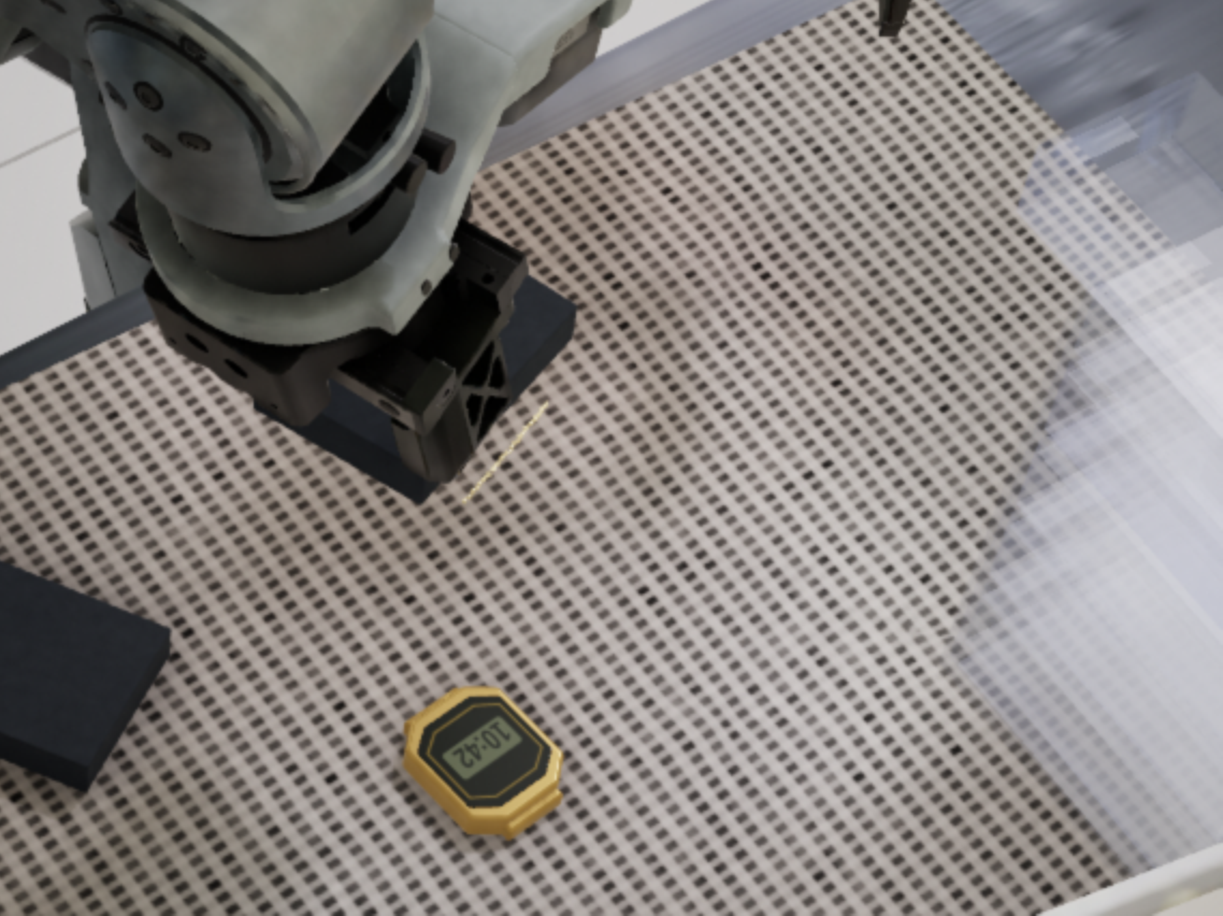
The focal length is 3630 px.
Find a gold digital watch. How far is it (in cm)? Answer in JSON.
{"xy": [516, 777], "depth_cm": 88.2}
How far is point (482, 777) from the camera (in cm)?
88.1
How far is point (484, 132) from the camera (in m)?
0.709
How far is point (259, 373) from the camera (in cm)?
71.1
